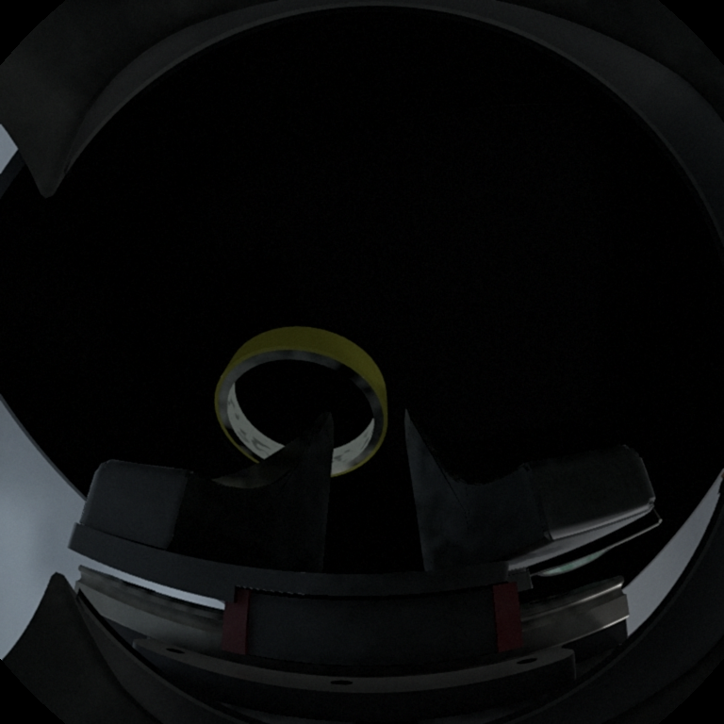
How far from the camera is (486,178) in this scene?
0.357 ft

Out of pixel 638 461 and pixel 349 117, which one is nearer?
pixel 638 461

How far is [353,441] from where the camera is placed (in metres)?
0.179

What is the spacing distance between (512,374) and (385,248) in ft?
0.304

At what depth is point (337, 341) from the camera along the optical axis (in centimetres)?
14.0

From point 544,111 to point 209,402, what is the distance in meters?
0.221

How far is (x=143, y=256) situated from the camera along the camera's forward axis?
12.3 centimetres

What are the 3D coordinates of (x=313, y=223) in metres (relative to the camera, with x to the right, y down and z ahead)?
(-0.019, -0.055, 0.120)

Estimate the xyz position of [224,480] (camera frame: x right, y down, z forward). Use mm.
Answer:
(-32, 28, 68)

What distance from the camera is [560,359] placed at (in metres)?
0.152

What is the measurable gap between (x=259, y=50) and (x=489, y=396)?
171 mm

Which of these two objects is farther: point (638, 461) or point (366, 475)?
point (366, 475)

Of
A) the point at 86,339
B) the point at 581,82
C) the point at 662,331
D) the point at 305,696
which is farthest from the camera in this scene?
the point at 662,331

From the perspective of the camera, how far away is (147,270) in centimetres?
12.7

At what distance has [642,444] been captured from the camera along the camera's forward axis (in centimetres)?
16.1

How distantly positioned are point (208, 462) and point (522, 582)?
174mm

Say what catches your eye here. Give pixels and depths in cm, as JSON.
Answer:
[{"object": "yellow tape roll", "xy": [368, 444], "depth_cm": 15.7}]

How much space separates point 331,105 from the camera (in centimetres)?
7.3
